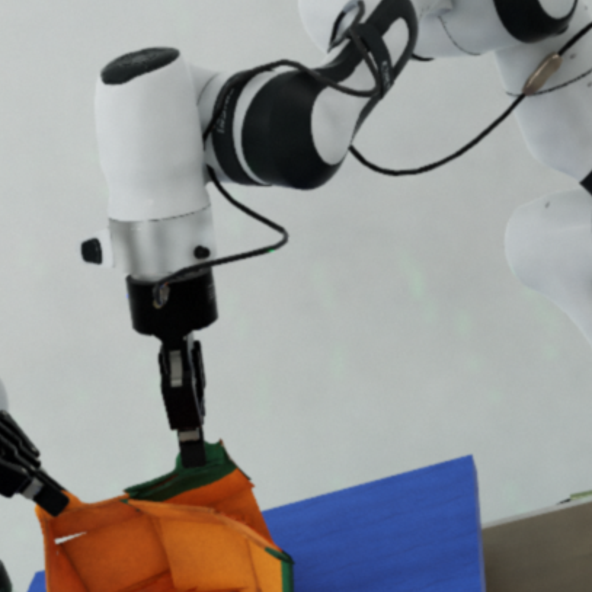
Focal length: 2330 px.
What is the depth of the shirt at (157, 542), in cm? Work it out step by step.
Real size: about 20.0 cm
Edge pixels: (45, 558), (267, 528)
Apparent size = sqrt((267 - 45)^2 + (558 - 528)^2) = 224 px
Depth = focal length * real size / apparent size = 2330 * 20.0 / 224 = 208.0 cm
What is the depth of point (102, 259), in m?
1.996
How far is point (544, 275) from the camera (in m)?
2.462
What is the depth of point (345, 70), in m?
1.974
